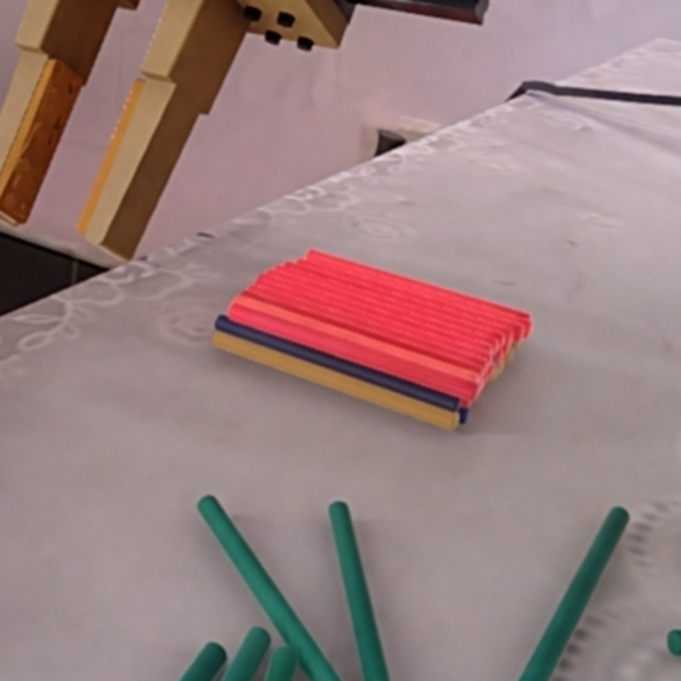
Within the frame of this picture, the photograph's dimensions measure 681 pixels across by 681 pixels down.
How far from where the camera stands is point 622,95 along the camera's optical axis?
0.700m

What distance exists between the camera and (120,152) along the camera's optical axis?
254 millimetres

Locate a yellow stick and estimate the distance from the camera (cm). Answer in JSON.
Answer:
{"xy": [239, 348], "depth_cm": 36.8}

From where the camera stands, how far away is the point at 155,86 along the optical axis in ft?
0.837

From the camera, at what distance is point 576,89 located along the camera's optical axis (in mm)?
728

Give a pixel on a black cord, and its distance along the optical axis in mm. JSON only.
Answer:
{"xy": [617, 95], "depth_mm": 703}

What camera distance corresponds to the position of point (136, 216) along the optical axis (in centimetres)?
25.9

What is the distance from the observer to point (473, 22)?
25.7 cm

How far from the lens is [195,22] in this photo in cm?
25.2

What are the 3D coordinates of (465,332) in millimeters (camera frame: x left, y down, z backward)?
(-35, -3, -370)

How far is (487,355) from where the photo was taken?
0.357 meters

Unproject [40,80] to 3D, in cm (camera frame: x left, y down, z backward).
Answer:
(6.4, -5.5, -26.5)

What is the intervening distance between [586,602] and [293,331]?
0.117m

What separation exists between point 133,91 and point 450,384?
0.409 feet
